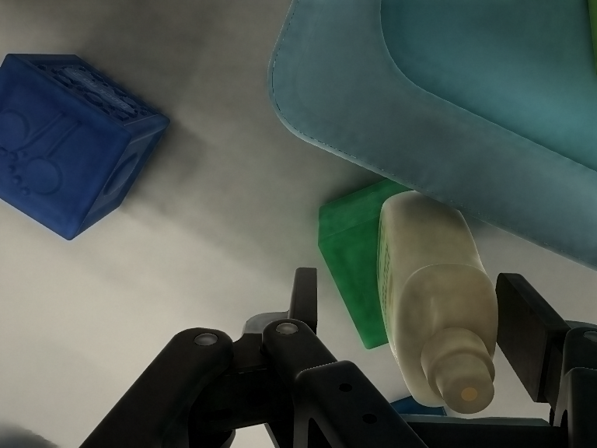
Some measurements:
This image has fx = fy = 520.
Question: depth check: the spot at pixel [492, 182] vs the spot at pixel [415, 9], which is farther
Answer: spot at pixel [415, 9]

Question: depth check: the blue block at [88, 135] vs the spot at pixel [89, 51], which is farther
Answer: spot at pixel [89, 51]

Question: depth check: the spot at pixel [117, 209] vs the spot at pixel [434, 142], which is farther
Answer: spot at pixel [117, 209]

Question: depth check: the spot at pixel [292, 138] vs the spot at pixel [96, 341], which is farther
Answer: spot at pixel [96, 341]

